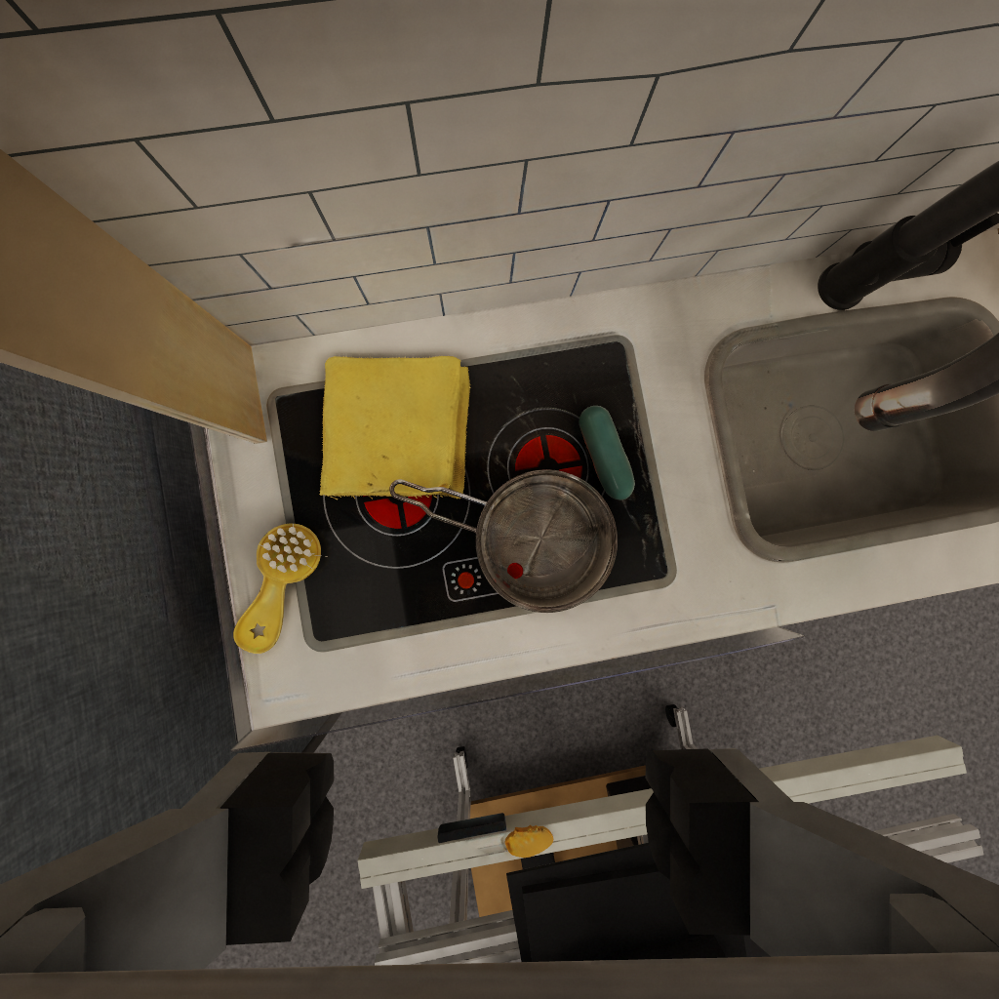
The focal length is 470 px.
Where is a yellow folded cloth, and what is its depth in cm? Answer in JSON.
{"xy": [408, 402], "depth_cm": 34.6}
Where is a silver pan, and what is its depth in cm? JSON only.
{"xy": [558, 564], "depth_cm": 35.1}
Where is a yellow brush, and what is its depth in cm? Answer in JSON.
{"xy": [278, 557], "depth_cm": 31.5}
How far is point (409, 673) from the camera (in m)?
0.350
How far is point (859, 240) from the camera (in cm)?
35.9
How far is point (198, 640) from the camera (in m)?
0.428
